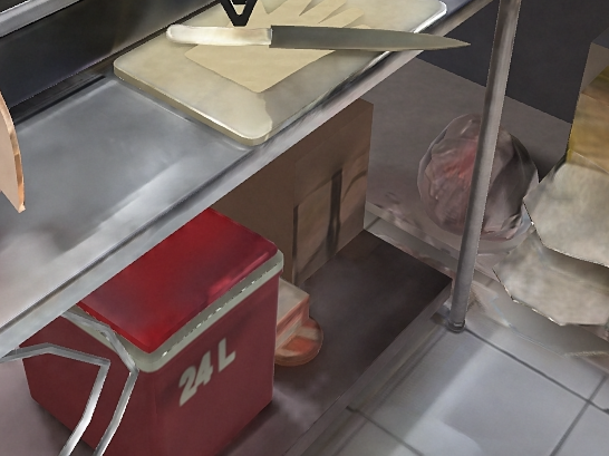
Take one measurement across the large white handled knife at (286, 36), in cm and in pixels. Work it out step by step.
Actual size ≈ 37.1 cm
Opposite edges: (166, 33), (467, 42)
Apparent size = √((467 - 166)² + (42 - 33)²) = 301 px
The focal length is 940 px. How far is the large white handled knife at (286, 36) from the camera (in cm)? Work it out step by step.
Depth = focal length · actual size / apparent size = 940 · 37.1 / 301 = 115.9 cm
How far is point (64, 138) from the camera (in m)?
1.025
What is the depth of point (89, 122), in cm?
105.0
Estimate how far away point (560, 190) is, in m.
1.833
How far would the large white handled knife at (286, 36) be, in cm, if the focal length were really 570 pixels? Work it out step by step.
Depth = focal length · actual size / apparent size = 570 · 37.1 / 301 = 70.3 cm
